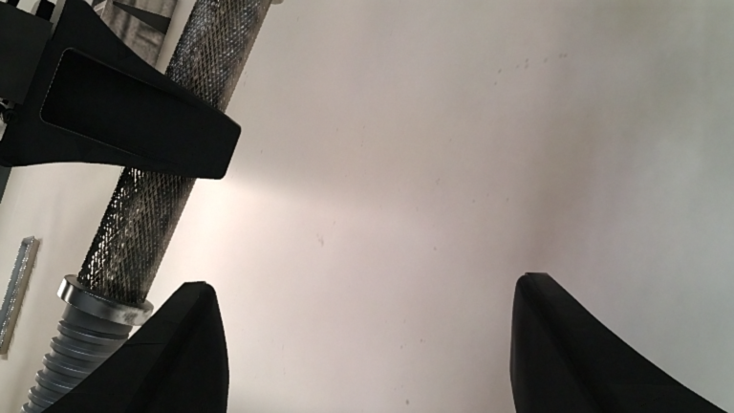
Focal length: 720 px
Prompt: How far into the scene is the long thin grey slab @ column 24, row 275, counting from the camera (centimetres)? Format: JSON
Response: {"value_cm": 134.1}

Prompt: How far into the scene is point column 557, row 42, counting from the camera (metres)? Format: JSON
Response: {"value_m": 0.322}

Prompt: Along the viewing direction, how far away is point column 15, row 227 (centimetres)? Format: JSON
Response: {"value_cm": 174.2}

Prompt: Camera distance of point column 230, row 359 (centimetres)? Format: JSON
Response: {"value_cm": 51.1}

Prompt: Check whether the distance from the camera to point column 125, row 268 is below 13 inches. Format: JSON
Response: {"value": true}

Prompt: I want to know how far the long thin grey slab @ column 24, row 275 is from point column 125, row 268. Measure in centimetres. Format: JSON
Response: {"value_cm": 123.0}

